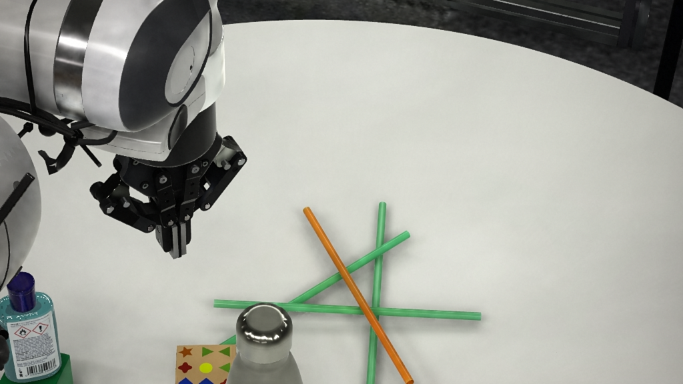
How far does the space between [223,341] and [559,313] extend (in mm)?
324

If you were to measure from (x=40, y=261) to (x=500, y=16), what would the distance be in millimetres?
1601

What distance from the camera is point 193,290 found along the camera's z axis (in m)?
1.608

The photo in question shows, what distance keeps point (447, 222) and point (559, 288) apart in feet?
0.448

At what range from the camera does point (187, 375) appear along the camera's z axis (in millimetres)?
1466

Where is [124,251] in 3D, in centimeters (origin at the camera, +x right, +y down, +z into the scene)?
(-21.4, 5.8, 164.1)

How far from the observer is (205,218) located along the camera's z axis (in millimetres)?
1676

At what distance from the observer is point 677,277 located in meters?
1.641

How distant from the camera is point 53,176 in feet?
5.613

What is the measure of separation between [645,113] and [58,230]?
64.1cm

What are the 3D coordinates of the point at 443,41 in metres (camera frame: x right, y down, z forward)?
(0.115, -0.171, 1.882)

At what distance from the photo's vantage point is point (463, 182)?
5.656ft

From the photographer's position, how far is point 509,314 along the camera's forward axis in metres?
1.600

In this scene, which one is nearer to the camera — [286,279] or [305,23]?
[286,279]

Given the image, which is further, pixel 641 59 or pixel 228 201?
pixel 641 59

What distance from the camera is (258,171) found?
5.660ft

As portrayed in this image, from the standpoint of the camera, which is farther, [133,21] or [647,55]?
[647,55]
